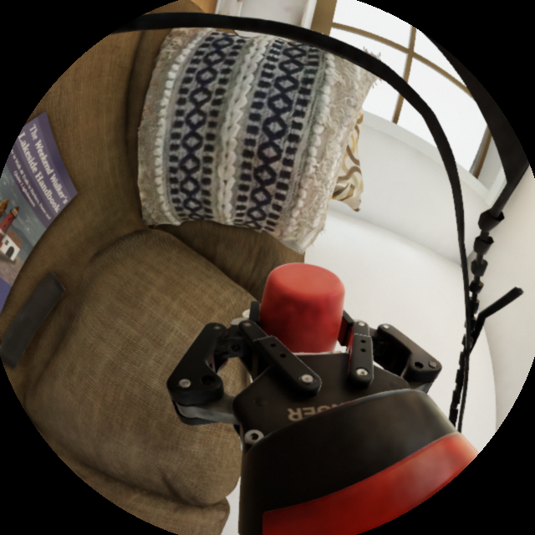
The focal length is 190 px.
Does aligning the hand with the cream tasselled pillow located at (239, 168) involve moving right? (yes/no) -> No.
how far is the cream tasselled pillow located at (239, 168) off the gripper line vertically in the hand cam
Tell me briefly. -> I'd say 6.7 inches up.
